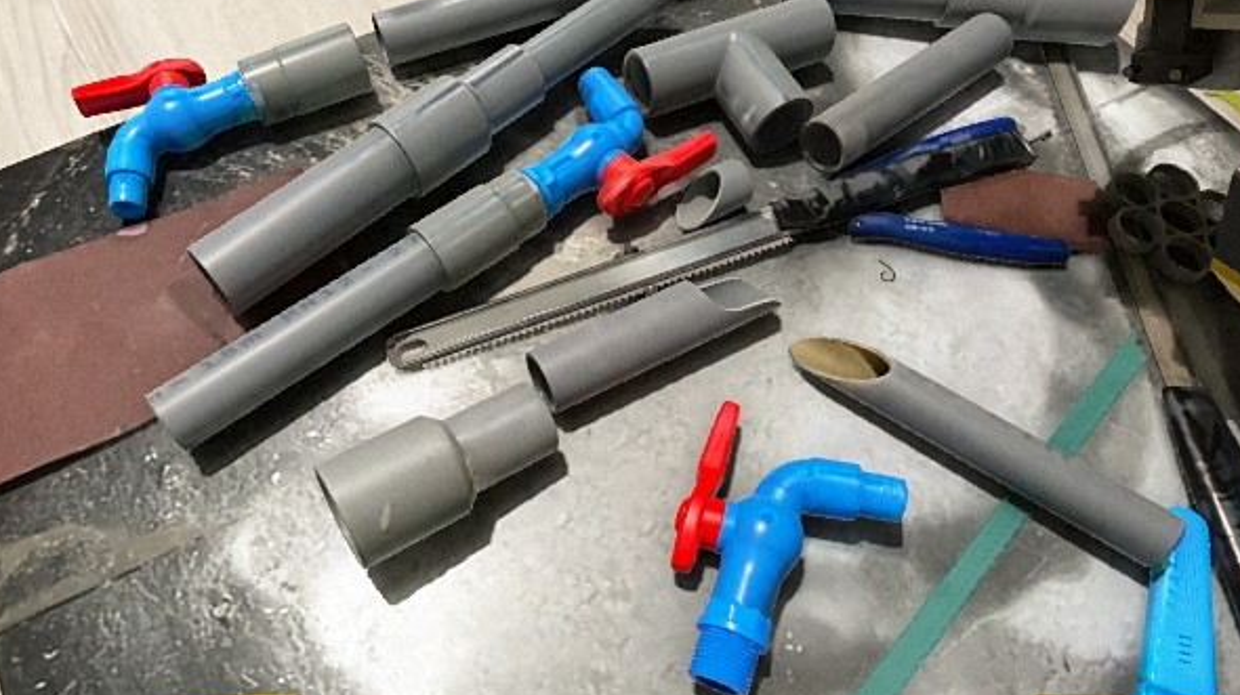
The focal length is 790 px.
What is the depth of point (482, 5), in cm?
40.4
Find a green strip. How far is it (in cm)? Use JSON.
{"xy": [898, 675], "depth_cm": 27.7}
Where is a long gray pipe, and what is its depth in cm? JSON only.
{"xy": [343, 183], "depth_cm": 33.8}
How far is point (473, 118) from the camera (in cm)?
35.7
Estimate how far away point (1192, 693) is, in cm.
26.8
